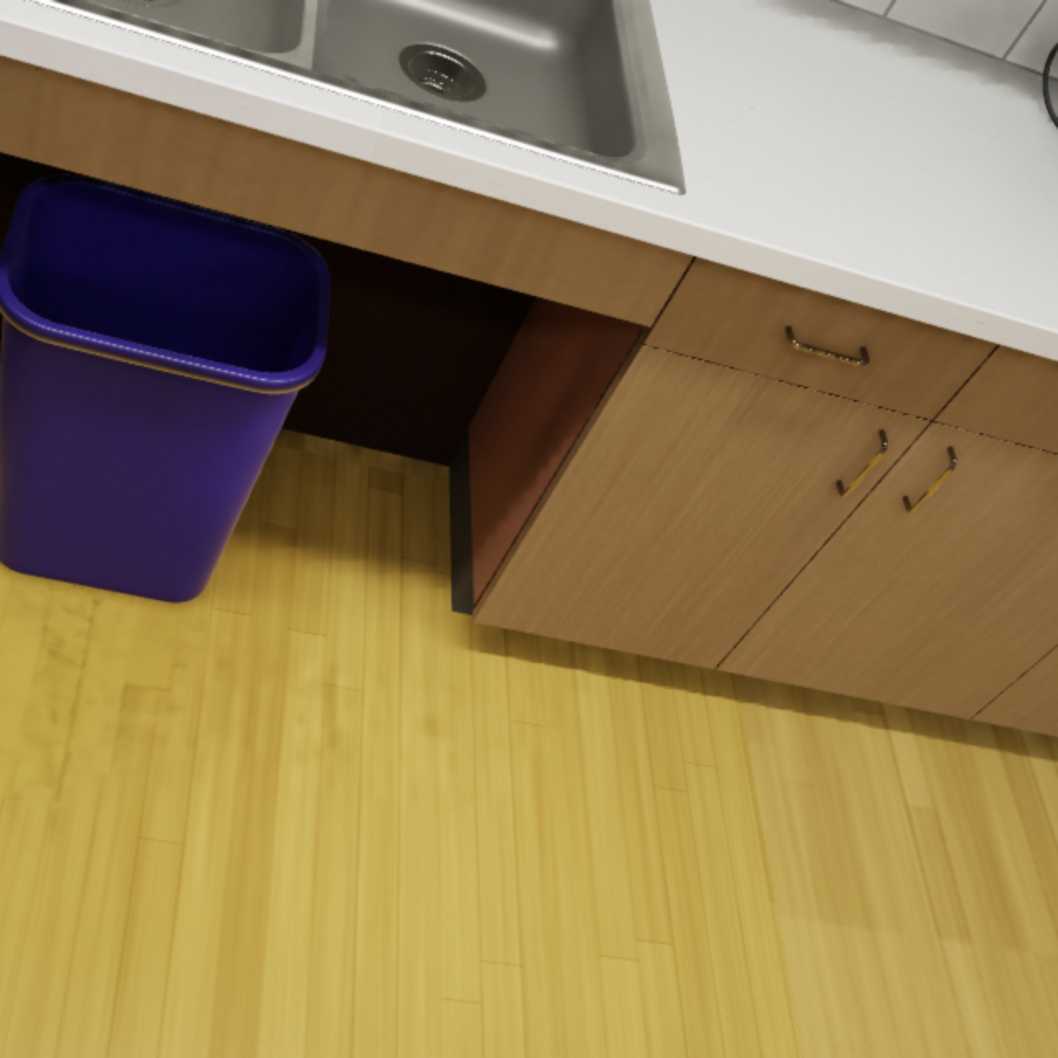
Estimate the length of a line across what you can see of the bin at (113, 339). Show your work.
Real span: about 33.5 cm
Edge pixels: (0, 360), (277, 435)
Apparent span = sqrt((277 - 0)^2 + (435 - 360)^2) = 287 px
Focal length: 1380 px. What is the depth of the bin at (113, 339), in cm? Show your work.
Distance = focal length * real span / apparent span = 1380 * 33.5 / 287 = 161.1 cm
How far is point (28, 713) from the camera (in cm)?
179.6
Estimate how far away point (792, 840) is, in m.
2.106
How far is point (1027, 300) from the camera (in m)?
1.596
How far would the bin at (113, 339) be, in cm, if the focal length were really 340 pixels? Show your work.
Distance = focal length * real span / apparent span = 340 * 33.5 / 287 = 39.7 cm
